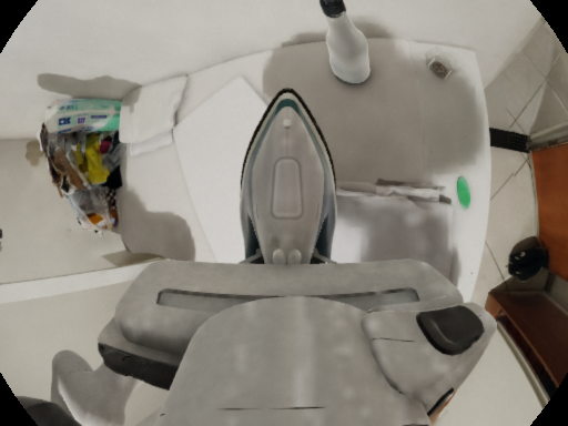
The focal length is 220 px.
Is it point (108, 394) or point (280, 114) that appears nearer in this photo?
point (280, 114)

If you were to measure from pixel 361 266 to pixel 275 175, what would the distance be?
8.1 cm

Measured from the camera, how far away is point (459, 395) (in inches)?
31.83

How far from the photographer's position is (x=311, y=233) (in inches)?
5.98

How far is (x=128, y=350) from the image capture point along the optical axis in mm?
75

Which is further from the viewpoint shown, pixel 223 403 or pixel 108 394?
pixel 108 394

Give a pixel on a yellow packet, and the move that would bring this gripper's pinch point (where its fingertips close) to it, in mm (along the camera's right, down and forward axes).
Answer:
[90, 153], offset (-735, -263, 406)

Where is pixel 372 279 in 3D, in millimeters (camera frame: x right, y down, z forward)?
(52, 39, 122)

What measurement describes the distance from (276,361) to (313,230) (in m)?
0.116

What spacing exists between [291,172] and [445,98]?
0.398 meters

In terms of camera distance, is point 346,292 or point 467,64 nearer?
point 346,292

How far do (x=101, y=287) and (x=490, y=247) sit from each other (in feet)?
9.140

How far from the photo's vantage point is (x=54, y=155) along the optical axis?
1.551ft

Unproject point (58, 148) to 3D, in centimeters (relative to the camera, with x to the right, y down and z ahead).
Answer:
(-78.7, -22.6, 47.2)

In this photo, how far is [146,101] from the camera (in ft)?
1.770

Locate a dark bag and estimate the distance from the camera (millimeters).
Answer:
[520,266], 741 millimeters

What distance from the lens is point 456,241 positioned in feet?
1.110

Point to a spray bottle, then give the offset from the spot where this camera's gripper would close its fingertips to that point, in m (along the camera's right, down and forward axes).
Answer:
[345, 64], offset (0.100, -0.285, 0.109)

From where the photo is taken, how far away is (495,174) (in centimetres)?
89.6

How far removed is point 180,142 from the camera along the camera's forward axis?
554mm
